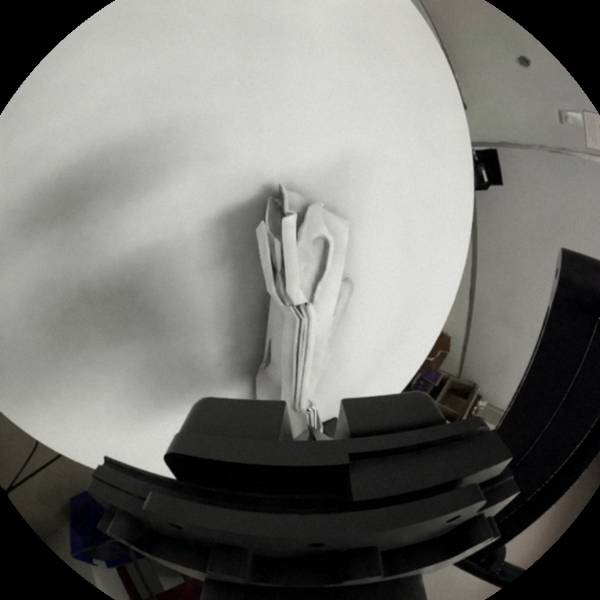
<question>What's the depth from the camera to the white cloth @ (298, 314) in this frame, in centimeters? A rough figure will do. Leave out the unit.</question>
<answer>11</answer>
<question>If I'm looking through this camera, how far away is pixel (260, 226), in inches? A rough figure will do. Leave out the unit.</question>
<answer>4</answer>
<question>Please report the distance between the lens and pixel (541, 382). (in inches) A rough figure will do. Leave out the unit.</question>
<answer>3</answer>
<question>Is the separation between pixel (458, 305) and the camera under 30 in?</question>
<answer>no</answer>
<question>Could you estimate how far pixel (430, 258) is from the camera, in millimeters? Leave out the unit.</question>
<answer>351</answer>
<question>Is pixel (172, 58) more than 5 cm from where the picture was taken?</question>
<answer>yes</answer>
